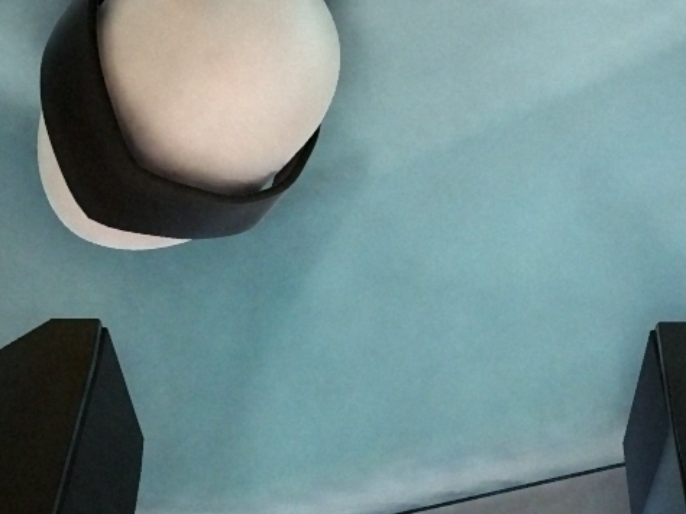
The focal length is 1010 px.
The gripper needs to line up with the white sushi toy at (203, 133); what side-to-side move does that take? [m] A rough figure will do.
0.02 m left

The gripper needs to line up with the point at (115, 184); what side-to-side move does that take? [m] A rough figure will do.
0.03 m left

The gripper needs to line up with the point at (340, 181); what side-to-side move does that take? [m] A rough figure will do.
0.01 m left

